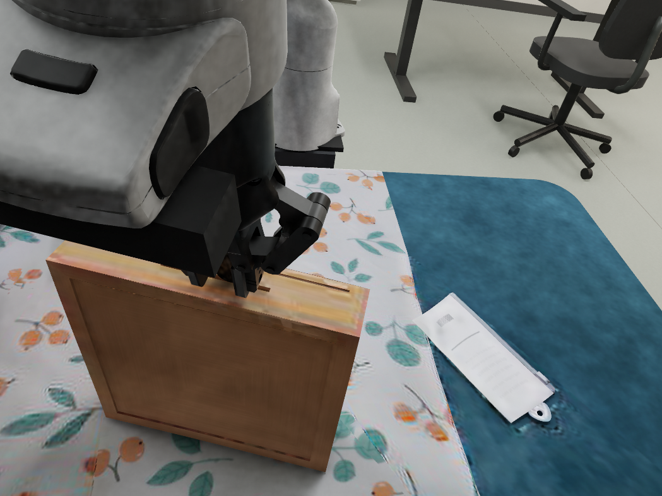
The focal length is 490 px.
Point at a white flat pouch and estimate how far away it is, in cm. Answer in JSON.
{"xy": [461, 330], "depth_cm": 62.8}
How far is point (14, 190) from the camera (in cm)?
12.7
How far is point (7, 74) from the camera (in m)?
0.131
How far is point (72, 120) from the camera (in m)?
0.128
